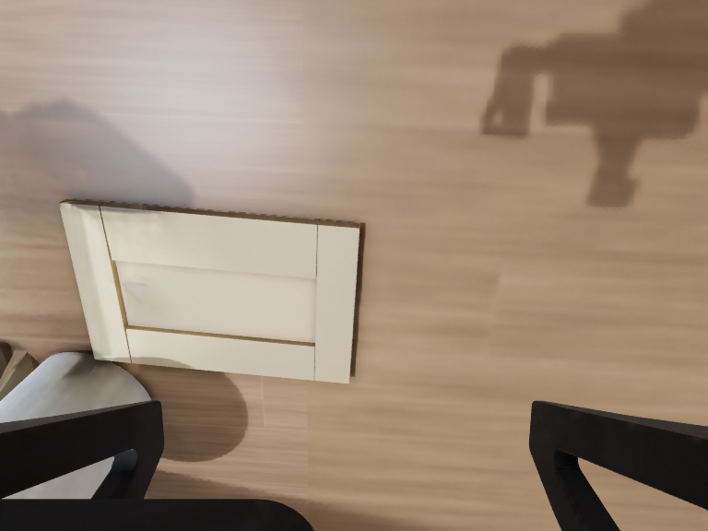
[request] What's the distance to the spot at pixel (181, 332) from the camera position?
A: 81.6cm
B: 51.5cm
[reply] B
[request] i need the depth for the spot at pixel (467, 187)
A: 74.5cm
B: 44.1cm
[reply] B
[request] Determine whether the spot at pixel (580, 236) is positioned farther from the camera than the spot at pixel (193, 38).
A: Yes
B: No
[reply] A
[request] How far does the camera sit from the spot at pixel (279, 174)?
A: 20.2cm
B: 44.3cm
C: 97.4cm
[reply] B
